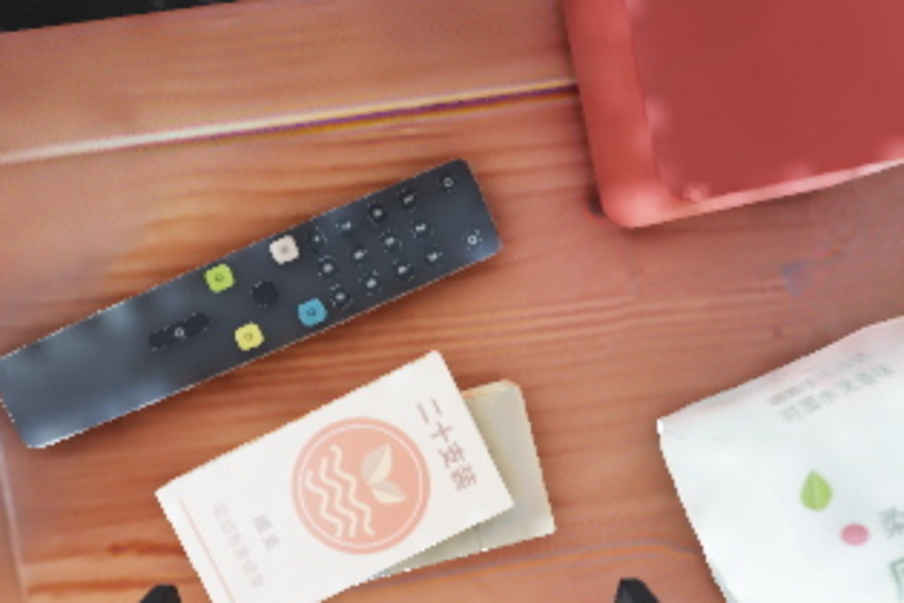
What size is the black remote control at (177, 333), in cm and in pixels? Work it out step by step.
Physical span ≈ 17.7 cm
Endpoints: (5, 408), (484, 202)
Apparent span = √((484 - 5)² + (408 - 202)²) = 521 px
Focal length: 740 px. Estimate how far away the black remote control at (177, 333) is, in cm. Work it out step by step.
Depth = focal length · physical span / apparent span = 740 · 17.7 / 521 = 25.1 cm
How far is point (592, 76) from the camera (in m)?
0.244
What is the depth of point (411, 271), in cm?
25.1
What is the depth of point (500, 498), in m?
0.235
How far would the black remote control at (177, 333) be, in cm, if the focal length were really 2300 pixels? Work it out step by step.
Depth = focal length · physical span / apparent span = 2300 · 17.7 / 521 = 78.1 cm
